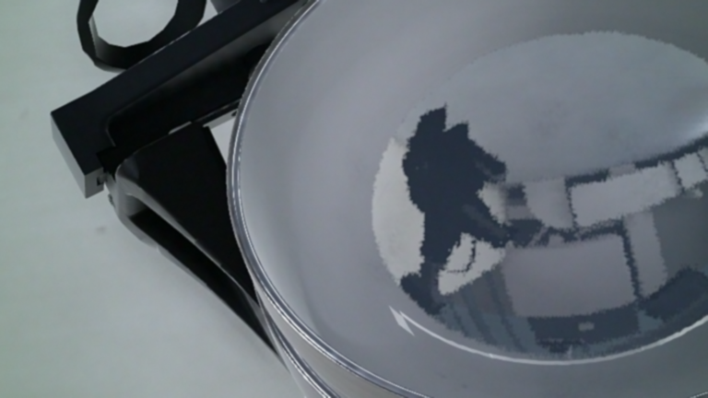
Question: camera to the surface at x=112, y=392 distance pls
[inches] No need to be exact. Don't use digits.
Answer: eighteen inches

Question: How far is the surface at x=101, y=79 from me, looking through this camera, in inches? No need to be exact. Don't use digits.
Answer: twenty-one inches

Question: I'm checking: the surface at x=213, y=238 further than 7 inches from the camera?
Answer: yes

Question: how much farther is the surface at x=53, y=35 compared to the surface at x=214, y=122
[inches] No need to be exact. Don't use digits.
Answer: four inches

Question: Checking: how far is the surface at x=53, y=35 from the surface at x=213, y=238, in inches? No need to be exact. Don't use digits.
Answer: six inches

